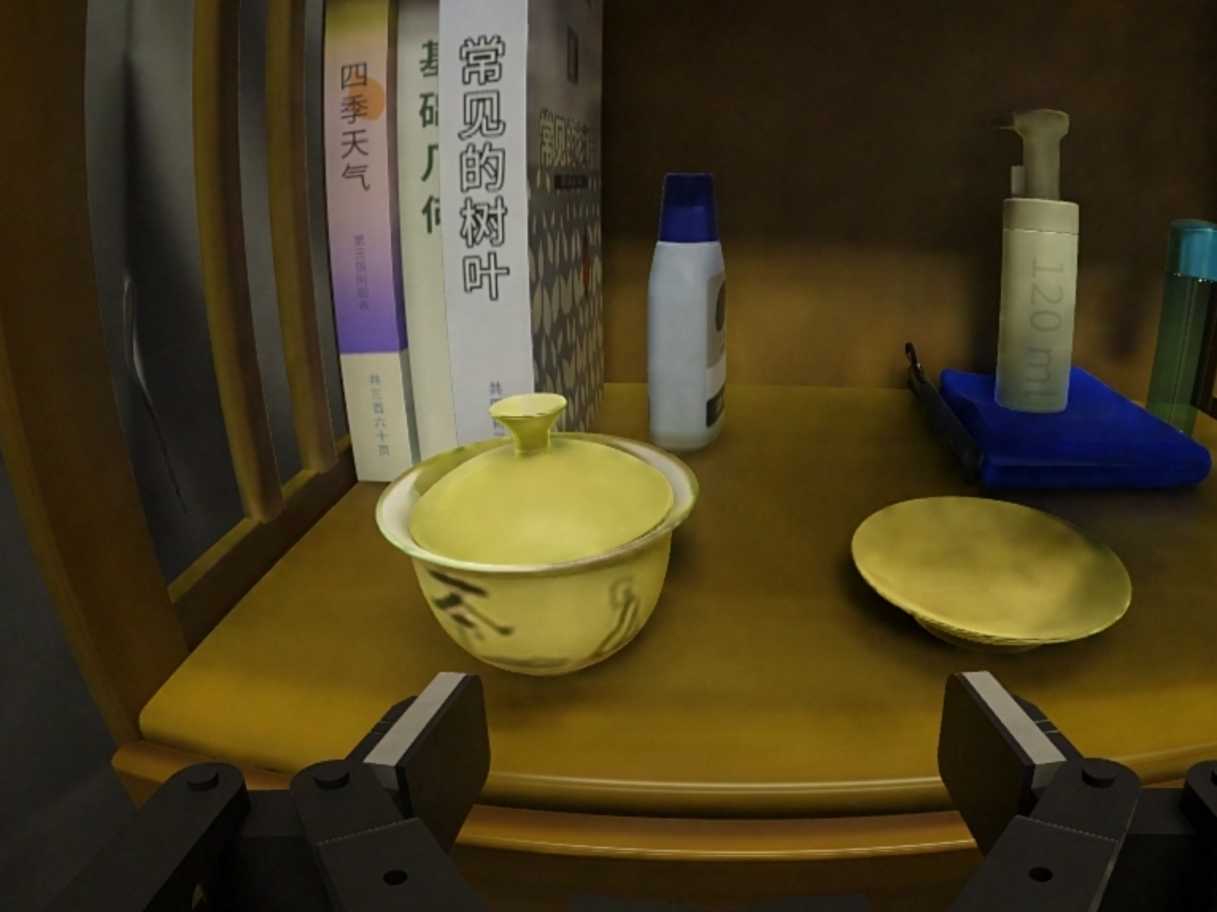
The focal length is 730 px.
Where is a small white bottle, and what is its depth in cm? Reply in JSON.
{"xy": [699, 413], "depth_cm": 35.8}
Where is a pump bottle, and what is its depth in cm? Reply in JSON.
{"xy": [1027, 269], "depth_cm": 38.0}
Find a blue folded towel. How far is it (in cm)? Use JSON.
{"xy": [1062, 455], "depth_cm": 31.9}
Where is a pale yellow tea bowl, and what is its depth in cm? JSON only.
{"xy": [622, 596], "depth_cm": 18.0}
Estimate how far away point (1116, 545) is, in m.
0.276
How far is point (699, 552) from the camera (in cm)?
27.3
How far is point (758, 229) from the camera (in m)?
0.445
